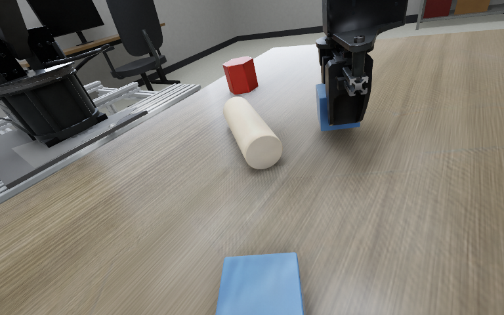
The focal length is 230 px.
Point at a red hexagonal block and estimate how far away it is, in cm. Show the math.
Position in the image: (239, 67)
Edge pixels: (237, 57), (244, 93)
Apparent size = √((244 - 237)² + (93 - 57)²) = 37 px
True size ≈ 5.3 cm
Depth = focal length × true size / apparent size = 230 × 5.3 / 37 = 32.9 cm
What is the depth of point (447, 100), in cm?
21.3
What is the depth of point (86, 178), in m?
0.235
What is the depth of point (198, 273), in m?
0.128
